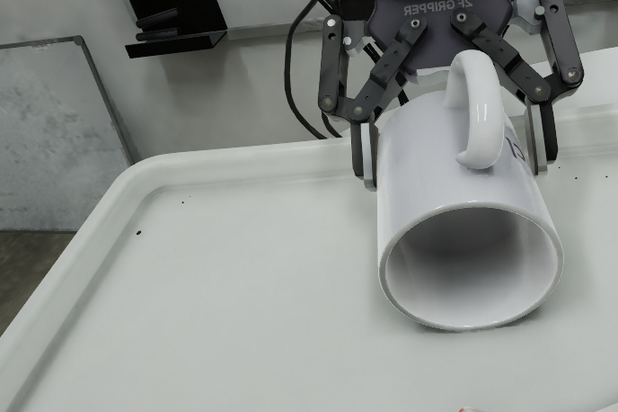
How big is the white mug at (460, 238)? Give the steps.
Real size ≈ 12.2 cm
Endpoints: (409, 101), (494, 327)
Size in pixels = √((494 − 409)² + (327 − 101)²) = 241 px
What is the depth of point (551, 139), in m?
0.297
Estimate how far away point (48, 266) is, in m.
1.551
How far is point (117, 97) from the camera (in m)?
1.392
